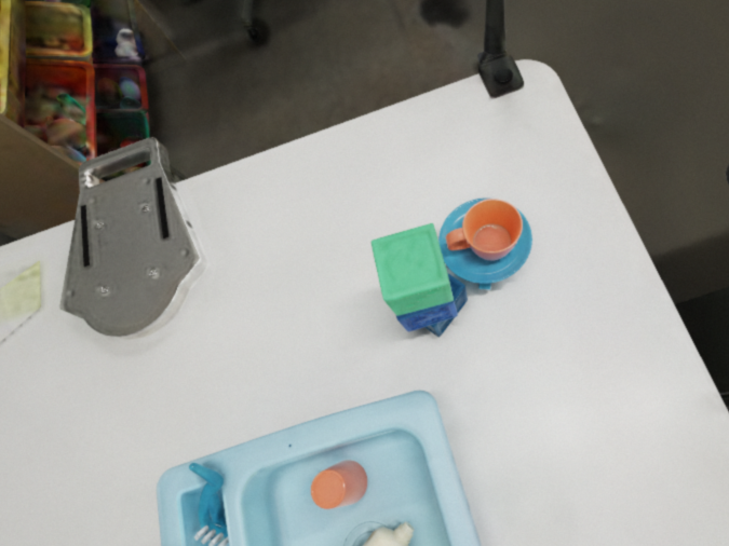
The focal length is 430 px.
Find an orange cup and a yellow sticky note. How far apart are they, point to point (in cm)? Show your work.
Orange cup: pixel (495, 228), depth ≈ 46.6 cm
Yellow sticky note: pixel (25, 288), depth ≈ 58.7 cm
Offset across the image ≈ 61.9 cm
Depth offset = 58.7 - 46.6 = 12.1 cm
Straight-line distance = sqrt(offset across the image^2 + depth offset^2) = sqrt(61.9^2 + 12.1^2) = 63.1 cm
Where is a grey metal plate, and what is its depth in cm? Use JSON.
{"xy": [131, 290], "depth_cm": 54.0}
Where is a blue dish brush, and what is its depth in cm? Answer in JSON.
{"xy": [216, 520], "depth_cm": 38.0}
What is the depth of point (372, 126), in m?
0.581
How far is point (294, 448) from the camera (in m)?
0.380
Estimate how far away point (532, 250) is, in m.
0.500
